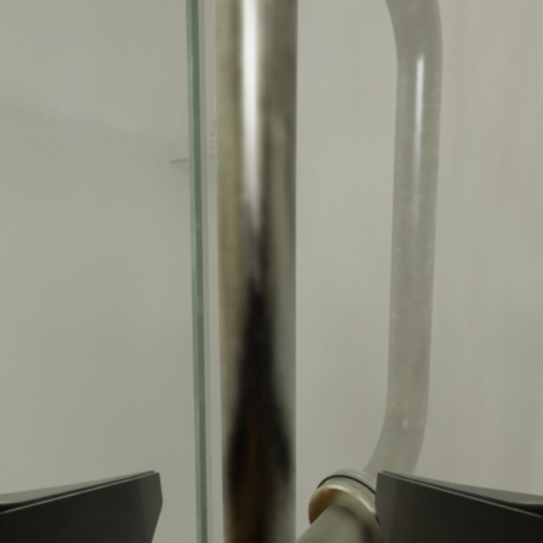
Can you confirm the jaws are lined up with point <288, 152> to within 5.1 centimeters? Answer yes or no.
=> no
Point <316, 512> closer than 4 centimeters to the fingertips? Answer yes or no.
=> no
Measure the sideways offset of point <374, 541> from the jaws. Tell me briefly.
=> Roughly 3.5 centimeters to the right for point <374, 541>.
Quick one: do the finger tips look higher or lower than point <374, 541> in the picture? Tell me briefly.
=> The finger tips are higher in the picture.
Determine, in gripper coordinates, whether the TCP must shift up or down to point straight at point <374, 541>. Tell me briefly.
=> Shift down.
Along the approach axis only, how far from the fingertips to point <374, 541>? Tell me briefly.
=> Around 1.3 centimeters to go.
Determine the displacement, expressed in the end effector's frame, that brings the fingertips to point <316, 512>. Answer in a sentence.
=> Move 1.8 centimeters to the right, 4.1 centimeters down and 2.6 centimeters forward.
